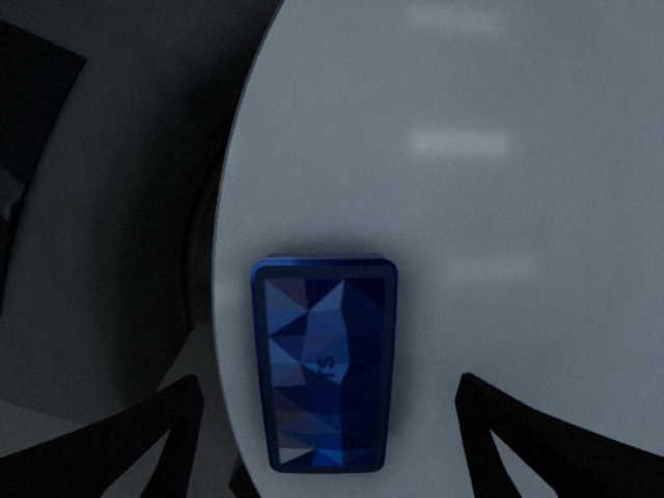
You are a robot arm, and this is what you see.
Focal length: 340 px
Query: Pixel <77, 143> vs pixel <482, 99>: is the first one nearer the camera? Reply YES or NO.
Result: NO.
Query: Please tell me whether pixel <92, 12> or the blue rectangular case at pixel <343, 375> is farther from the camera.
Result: Pixel <92, 12>.
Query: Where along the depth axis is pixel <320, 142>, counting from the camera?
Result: ~11.9 cm.
